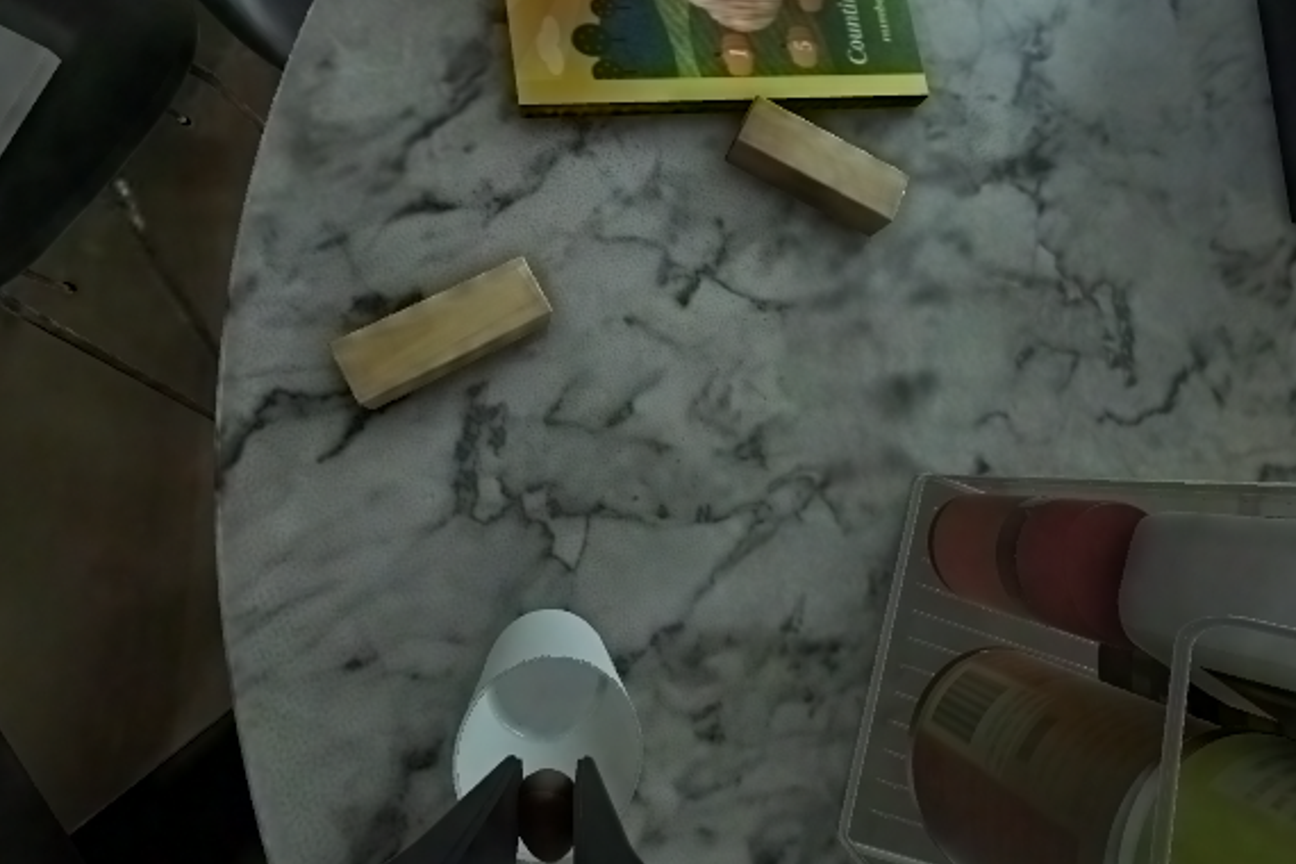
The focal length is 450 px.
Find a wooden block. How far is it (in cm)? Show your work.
Location: (824, 180)
Edges: (739, 127), (897, 210)
Size in the image = sqrt((897 - 739)^2 + (210 - 127)^2) = 178 px
Real size: about 7.7 cm
Distance from the camera = focal length * real size / size in the image = 450 * 7.7 / 178 = 19.5 cm
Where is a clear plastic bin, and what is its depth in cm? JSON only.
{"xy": [1024, 735], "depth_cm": 12.3}
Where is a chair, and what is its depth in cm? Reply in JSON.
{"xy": [148, 37], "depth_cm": 45.9}
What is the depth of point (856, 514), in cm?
18.6
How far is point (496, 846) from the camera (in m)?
0.064
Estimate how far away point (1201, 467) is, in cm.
21.1
